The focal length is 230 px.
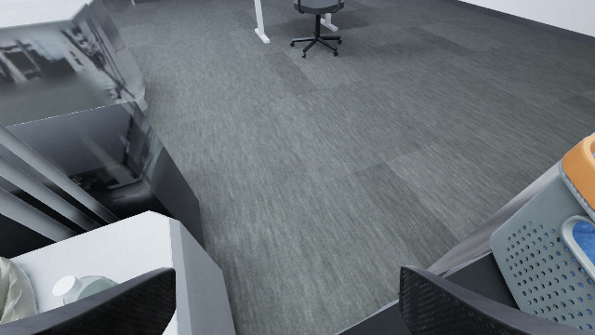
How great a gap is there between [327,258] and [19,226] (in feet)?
3.455

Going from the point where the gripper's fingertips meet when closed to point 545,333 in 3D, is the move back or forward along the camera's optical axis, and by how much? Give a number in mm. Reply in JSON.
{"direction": "back", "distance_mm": 54}

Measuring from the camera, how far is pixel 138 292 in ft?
0.259

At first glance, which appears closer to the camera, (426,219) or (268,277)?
(268,277)

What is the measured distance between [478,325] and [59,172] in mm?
735

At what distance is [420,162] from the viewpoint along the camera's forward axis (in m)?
1.476

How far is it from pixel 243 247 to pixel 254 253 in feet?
0.217

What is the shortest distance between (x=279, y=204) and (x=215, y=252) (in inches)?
16.08

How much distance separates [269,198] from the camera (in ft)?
4.323

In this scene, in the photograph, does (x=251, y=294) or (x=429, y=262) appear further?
(x=429, y=262)

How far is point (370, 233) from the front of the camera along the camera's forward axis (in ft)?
3.806

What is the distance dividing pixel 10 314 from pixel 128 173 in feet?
1.114

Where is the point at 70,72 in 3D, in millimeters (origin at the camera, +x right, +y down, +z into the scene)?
(-1356, -568, 1345)

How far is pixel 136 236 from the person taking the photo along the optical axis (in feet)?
1.900

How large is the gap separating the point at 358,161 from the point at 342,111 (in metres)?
0.576

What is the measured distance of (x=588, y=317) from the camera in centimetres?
21.5

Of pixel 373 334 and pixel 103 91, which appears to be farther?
pixel 103 91

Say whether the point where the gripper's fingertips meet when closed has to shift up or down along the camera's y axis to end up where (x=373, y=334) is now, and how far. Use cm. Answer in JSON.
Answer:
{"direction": "down", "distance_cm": 15.7}

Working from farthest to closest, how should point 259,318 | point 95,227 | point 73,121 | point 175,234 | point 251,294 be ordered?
1. point 251,294
2. point 259,318
3. point 73,121
4. point 95,227
5. point 175,234

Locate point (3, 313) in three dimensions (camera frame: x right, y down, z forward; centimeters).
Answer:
(-56.3, 27.9, 43.2)

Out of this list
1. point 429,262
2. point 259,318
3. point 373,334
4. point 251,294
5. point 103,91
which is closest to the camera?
point 373,334

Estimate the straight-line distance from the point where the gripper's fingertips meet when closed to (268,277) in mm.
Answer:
1040

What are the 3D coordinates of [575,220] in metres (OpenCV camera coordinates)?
(0.272, 0.051, 0.221)

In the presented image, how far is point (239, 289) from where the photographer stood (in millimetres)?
1000

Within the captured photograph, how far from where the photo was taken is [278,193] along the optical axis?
4.405ft

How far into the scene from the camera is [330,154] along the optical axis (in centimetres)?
154.3

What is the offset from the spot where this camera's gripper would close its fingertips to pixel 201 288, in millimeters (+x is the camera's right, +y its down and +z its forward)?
(-264, 283, 527)
